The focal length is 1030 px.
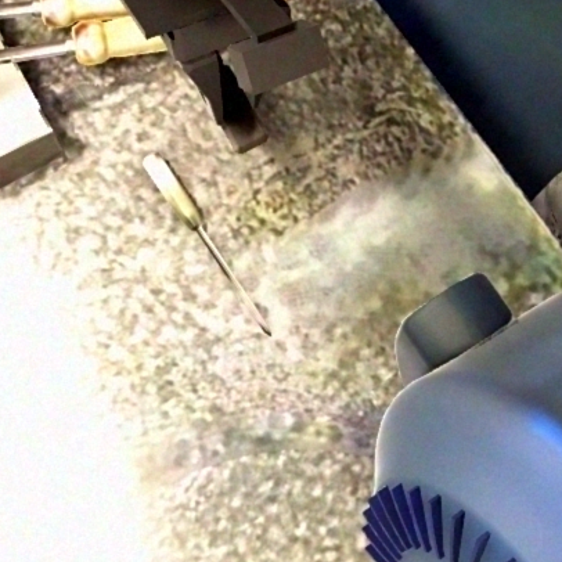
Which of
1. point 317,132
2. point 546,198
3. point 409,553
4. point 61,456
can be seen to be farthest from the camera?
point 546,198

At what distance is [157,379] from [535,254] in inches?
10.81

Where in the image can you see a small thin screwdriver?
(165,179)

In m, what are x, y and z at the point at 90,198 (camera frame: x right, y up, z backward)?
(-0.133, 0.058, -0.719)

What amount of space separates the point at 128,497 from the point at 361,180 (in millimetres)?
269

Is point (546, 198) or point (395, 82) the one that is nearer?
point (395, 82)

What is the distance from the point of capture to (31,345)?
2.286 feet

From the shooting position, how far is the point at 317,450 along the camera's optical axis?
0.689 metres

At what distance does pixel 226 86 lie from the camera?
0.648 meters

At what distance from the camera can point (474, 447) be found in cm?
43.9

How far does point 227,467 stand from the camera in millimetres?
685

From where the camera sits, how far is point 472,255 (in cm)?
72.0

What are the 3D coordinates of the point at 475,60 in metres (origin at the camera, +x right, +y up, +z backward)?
(0.294, 0.334, -1.559)

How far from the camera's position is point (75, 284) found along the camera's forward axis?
706 millimetres

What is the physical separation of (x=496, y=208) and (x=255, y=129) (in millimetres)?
192

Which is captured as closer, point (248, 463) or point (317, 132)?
point (248, 463)

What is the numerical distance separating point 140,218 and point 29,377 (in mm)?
132

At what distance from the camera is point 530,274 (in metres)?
0.719
